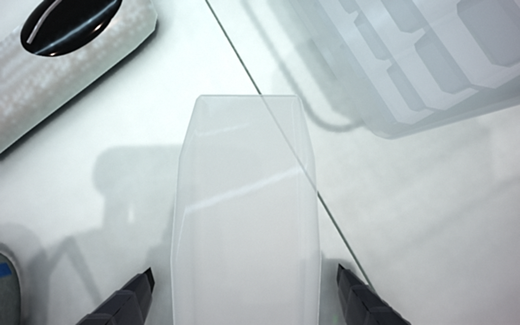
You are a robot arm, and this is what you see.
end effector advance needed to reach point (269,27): 3.1 inches
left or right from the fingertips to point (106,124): left
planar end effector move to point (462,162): right by 4.8 inches and up by 1.6 inches
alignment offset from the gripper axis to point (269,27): right by 0.5 inches and up by 4.5 inches
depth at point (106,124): 4.8 inches
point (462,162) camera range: 4.9 inches
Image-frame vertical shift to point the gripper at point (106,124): up
